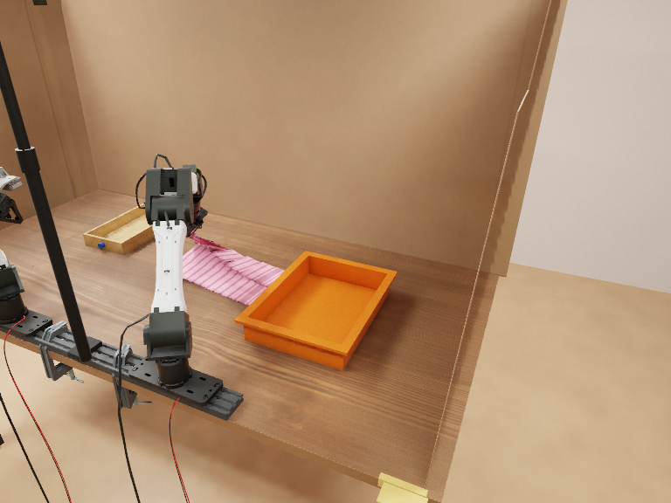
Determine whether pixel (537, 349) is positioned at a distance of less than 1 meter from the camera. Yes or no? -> no
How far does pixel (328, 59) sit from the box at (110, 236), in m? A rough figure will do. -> approx. 0.9 meters
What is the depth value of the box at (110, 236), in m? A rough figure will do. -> approx. 1.6 meters
